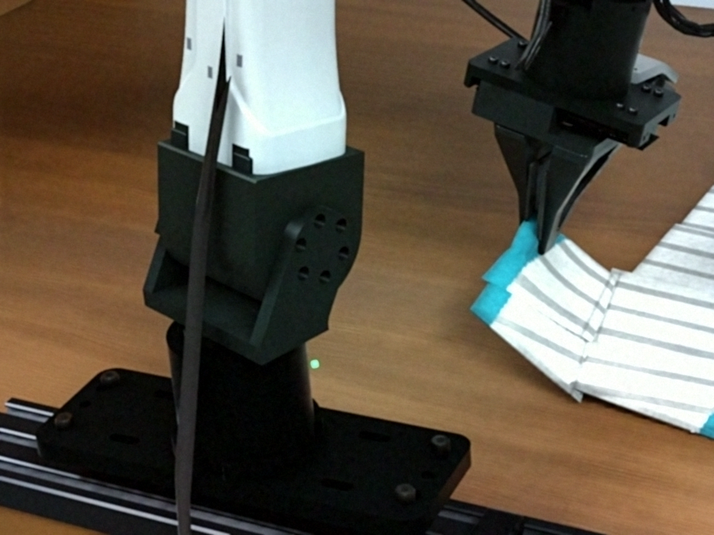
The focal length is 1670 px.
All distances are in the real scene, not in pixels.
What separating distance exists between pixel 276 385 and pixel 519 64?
22.0cm

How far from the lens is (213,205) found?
27.82 inches

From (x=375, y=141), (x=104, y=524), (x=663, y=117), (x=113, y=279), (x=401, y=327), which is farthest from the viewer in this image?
(x=375, y=141)

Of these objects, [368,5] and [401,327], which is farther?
[368,5]

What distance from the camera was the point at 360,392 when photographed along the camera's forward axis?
89.1 cm

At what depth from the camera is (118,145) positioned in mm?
1198

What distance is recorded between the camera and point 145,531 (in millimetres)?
779

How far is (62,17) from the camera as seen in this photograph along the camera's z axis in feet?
4.76

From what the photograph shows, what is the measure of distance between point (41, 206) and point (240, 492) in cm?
43.0

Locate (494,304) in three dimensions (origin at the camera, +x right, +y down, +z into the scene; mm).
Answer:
(74, 20, 892)

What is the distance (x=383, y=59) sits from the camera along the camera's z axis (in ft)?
4.34

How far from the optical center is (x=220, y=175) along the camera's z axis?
0.70 metres

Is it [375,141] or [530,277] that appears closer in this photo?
[530,277]

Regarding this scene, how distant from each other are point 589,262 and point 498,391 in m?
0.11

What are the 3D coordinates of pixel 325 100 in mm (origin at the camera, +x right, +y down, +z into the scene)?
(-13, -70, 704)

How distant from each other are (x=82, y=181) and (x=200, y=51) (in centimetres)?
47.1

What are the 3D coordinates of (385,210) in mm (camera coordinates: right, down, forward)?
(18, -37, 1083)

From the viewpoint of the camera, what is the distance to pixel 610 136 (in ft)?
2.87

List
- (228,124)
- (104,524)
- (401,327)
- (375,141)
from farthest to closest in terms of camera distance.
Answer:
(375,141) > (401,327) > (104,524) > (228,124)

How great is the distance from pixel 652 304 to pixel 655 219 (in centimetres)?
13.0

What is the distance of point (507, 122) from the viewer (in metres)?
0.88

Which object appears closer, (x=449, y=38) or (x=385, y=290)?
(x=385, y=290)

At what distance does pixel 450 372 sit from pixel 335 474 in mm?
176
